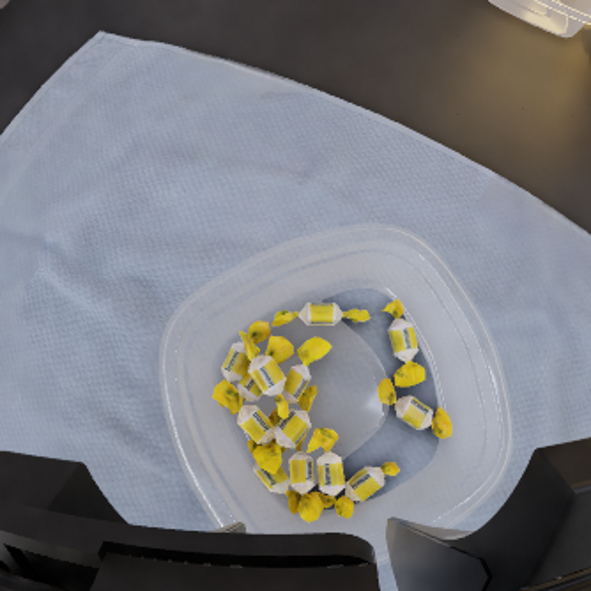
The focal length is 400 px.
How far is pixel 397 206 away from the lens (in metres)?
0.275

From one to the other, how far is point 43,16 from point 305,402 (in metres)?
0.548

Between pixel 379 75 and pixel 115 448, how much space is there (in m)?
0.359

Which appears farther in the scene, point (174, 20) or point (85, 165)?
point (174, 20)

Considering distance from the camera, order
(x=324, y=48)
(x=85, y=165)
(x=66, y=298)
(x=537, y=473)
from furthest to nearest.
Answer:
(x=324, y=48)
(x=85, y=165)
(x=66, y=298)
(x=537, y=473)

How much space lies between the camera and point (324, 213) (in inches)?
10.81

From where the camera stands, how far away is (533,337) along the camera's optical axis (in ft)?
0.817

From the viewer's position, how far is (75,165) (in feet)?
0.932

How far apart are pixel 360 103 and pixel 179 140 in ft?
0.486

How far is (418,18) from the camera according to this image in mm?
337

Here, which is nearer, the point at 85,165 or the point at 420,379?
the point at 420,379

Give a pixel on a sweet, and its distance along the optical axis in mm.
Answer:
(264, 368), 223 mm

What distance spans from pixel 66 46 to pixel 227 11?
182 millimetres

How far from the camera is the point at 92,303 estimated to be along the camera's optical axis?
0.828 ft

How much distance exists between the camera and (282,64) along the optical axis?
1.038 ft

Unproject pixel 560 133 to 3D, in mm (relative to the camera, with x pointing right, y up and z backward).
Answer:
(248, 156, -303)

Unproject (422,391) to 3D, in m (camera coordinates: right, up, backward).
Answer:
(0.080, -0.061, -0.242)

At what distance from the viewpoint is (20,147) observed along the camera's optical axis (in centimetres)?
29.3
